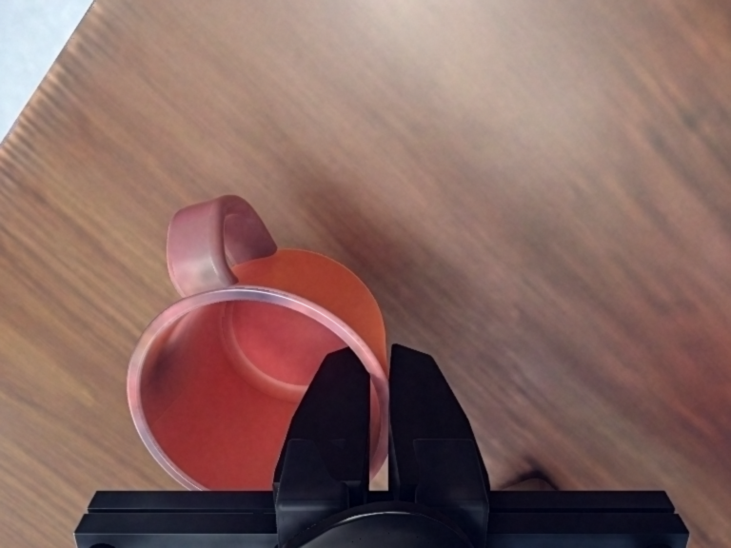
the spot at pixel (147,469) or the spot at pixel (142,292) nearer camera: The spot at pixel (142,292)
the spot at pixel (327,156) distance from viewpoint: 19 centimetres
straight-line distance the spot at pixel (147,469) to the spot at pixel (142,292): 8 centimetres
the spot at pixel (542,302) depth value: 20 centimetres
Distance (the spot at pixel (158,540), the spot at pixel (542,302)): 14 centimetres
